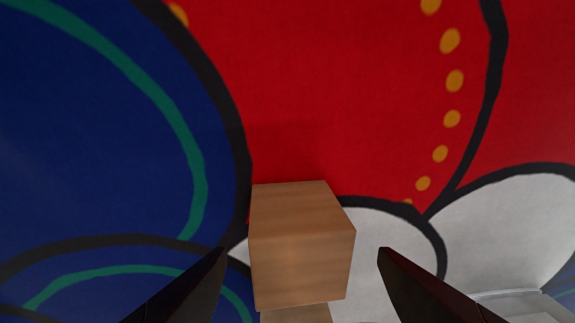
farther target (the spot at [515, 228], the brown wooden block at pixel [288, 259]):
the spot at [515, 228]
the brown wooden block at pixel [288, 259] → the spot at [515, 228] length:
0.231 meters
lens-to-spot at [562, 188] distance:
0.167 meters
